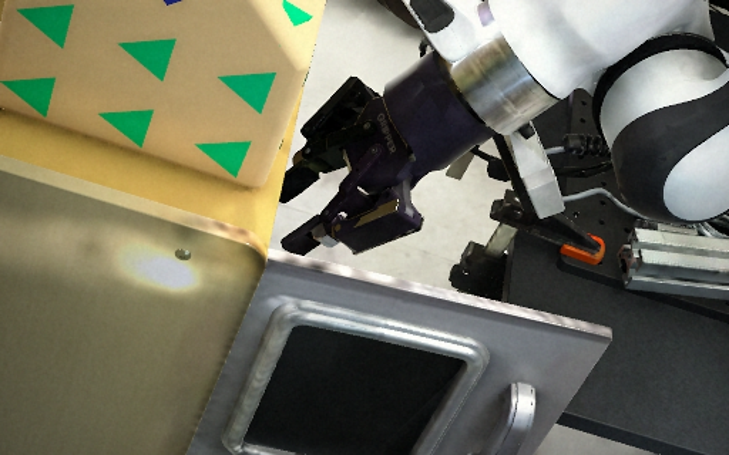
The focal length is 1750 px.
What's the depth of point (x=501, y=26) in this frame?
3.9 ft
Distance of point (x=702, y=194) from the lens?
3.8 ft
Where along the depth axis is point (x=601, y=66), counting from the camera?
3.9 ft
